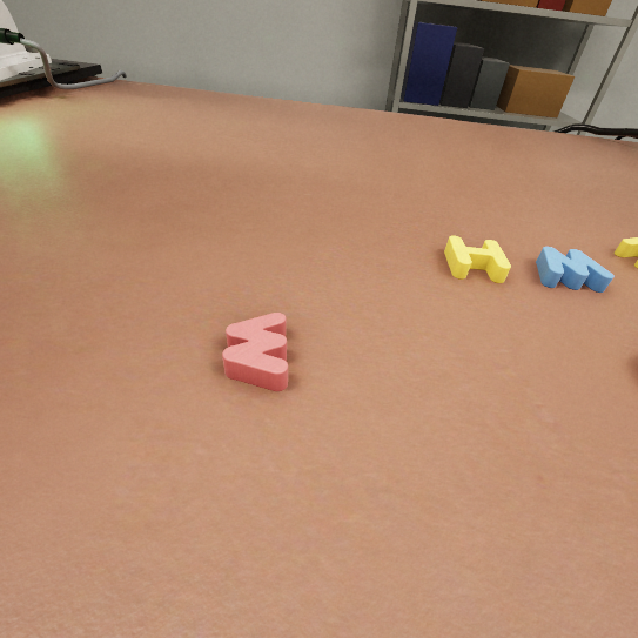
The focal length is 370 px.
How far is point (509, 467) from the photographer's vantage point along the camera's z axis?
12.0cm

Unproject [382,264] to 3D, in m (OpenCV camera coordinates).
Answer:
(0.038, -0.031, 0.214)

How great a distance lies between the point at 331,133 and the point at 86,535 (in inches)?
17.18

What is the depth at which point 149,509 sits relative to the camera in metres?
0.105

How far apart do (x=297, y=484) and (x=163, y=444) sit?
4.5 cm

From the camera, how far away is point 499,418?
0.442ft

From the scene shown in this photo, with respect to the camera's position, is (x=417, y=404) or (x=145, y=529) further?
(x=417, y=404)

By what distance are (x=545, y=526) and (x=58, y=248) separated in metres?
0.248

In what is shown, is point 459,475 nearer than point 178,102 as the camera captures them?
Yes

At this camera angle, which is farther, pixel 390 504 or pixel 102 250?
pixel 102 250

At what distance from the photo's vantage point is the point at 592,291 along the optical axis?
0.208 m

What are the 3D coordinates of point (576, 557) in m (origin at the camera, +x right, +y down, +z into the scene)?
(0.073, 0.067, 0.100)

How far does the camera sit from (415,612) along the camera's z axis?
8.9 cm

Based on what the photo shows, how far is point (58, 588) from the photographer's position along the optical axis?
0.295ft

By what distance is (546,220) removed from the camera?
0.930 ft

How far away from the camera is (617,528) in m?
0.106

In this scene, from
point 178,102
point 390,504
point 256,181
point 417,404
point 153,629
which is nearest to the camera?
point 153,629

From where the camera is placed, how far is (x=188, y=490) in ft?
0.358

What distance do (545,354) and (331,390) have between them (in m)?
0.102

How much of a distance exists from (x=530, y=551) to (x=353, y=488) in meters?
0.052

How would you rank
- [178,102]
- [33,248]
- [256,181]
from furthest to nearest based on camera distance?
[178,102] > [256,181] > [33,248]

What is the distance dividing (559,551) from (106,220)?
26.8 cm

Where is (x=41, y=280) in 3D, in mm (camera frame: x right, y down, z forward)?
(-131, -18, 182)
